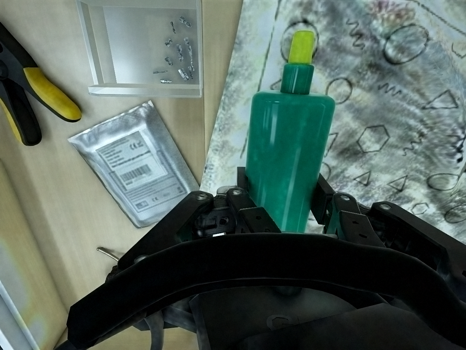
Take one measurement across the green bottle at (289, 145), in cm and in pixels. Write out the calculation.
Actual size ≈ 4.5 cm
Opposite edges: (248, 136), (323, 154)
Size in the image = √((323 - 248)² + (154 - 136)²) = 77 px
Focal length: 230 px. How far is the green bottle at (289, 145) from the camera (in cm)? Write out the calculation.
Distance from the camera = focal length · actual size / size in the image = 230 · 4.5 / 77 = 13.4 cm
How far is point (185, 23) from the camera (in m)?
0.279
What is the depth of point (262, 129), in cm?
12.6
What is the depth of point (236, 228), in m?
0.105
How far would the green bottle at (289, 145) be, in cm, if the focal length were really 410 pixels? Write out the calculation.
Distance from the camera = focal length · actual size / size in the image = 410 · 4.5 / 77 = 24.0 cm
